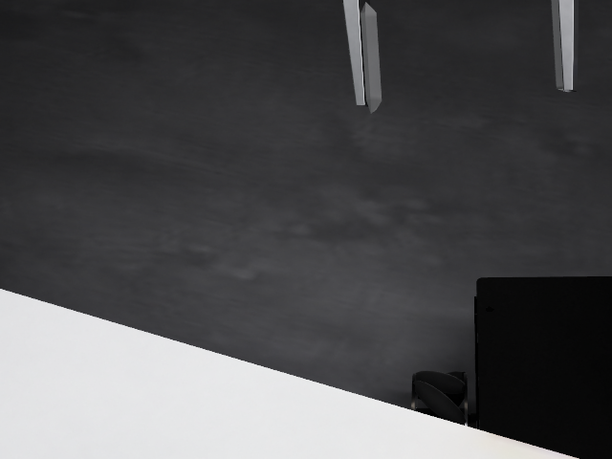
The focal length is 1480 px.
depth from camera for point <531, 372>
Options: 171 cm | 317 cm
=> 171 cm
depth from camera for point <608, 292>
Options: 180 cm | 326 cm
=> 180 cm
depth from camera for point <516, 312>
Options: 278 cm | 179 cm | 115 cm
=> 179 cm
